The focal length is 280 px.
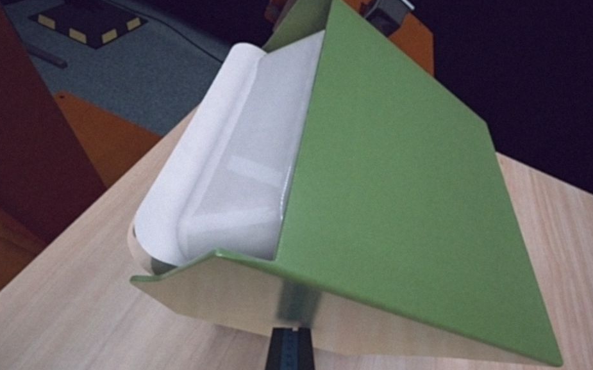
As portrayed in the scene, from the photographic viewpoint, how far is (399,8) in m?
0.20

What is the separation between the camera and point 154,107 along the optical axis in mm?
1147

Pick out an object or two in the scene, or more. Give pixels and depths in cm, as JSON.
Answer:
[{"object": "green box", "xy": [385, 159], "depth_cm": 9.8}]

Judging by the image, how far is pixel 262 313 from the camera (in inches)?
4.24

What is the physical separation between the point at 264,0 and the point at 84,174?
1.24 meters

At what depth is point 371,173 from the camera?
90 millimetres

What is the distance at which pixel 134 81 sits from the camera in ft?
3.95

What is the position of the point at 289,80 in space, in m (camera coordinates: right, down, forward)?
(-0.003, -0.045, 0.121)

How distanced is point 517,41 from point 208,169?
146.9cm

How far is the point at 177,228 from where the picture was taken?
0.10 metres

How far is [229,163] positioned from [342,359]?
0.646 ft

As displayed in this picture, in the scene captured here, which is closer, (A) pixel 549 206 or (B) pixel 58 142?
(A) pixel 549 206

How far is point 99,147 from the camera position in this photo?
68.6 centimetres

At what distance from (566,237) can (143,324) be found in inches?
19.24

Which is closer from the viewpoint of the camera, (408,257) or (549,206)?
(408,257)

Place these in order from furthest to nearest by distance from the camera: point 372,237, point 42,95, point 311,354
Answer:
point 42,95, point 311,354, point 372,237

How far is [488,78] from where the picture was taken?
1.23 m

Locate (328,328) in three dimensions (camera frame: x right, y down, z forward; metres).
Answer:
(0.013, 0.059, 0.113)
